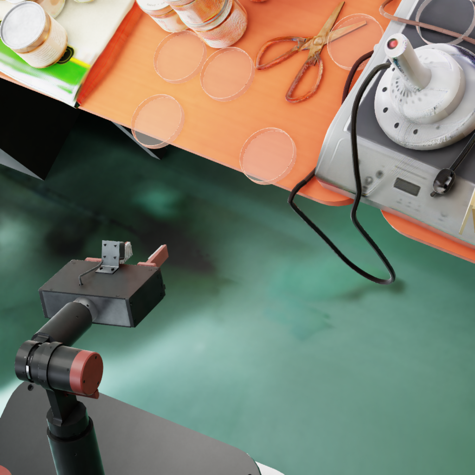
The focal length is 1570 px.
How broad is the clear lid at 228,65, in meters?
around 0.1 m
